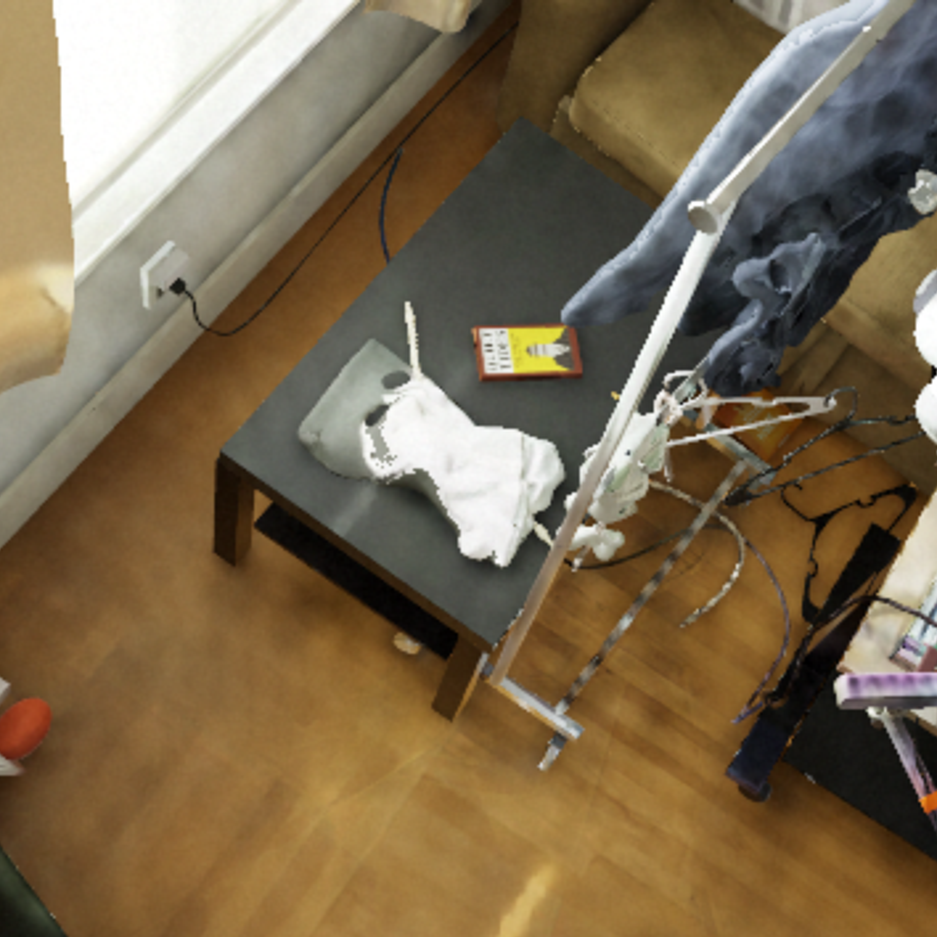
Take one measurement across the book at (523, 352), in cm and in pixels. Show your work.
Real size ≈ 18.2 cm
Edge pixels: (476, 354), (579, 350)
Size in pixels = √((579 - 476)² + (354 - 350)²) = 103 px
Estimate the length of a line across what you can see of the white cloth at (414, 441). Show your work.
Real size ≈ 40.8 cm
Edge pixels: (328, 387), (534, 516)
Size in pixels = √((534 - 328)² + (516 - 387)²) = 243 px
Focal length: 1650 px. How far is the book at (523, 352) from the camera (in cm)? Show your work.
Distance from the camera = focal length · real size / size in pixels = 1650 · 18.2 / 103 = 291.6 cm
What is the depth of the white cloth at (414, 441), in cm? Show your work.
Distance from the camera = focal length · real size / size in pixels = 1650 · 40.8 / 243 = 277.0 cm
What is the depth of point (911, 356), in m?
3.127
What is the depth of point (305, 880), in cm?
289.4
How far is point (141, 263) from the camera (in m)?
2.806
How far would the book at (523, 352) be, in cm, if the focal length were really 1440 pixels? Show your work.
Distance from the camera = focal length · real size / size in pixels = 1440 · 18.2 / 103 = 254.4 cm
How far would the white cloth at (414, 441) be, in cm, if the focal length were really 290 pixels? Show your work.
Distance from the camera = focal length · real size / size in pixels = 290 · 40.8 / 243 = 48.7 cm
